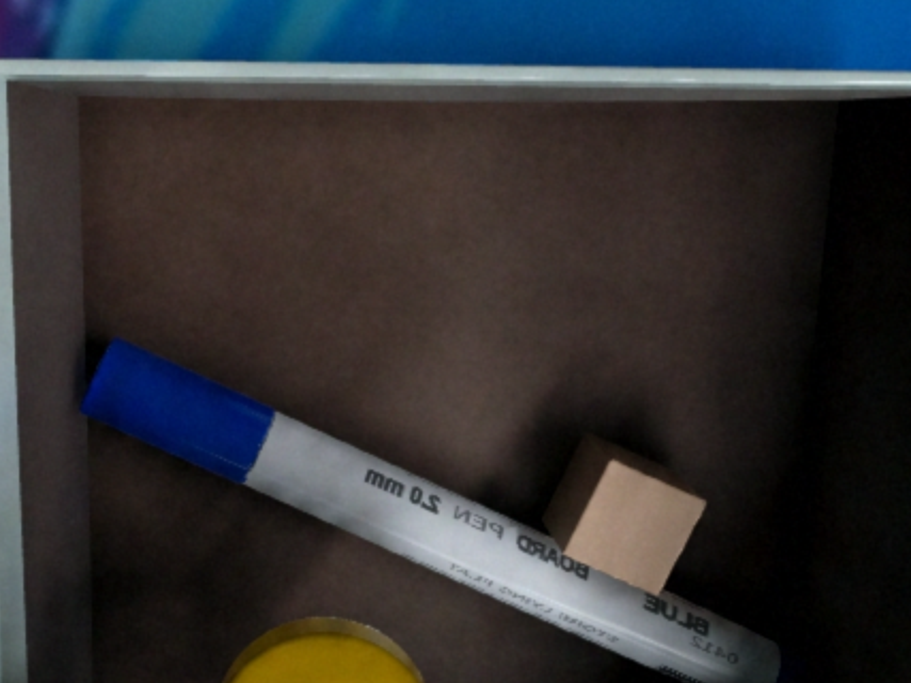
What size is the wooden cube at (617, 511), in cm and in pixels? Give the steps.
True size ≈ 2.7 cm
Edges: (559, 482), (684, 545)
Size in the image = √((684 - 559)² + (545 - 482)²) = 140 px
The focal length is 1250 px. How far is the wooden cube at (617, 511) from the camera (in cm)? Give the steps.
Depth = focal length · true size / size in the image = 1250 · 2.7 / 140 = 24.1 cm
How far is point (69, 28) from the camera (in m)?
0.227
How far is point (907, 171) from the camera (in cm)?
20.5
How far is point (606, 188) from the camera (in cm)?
23.3
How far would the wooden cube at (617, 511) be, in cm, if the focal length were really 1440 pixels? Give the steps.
Depth = focal length · true size / size in the image = 1440 · 2.7 / 140 = 27.8 cm
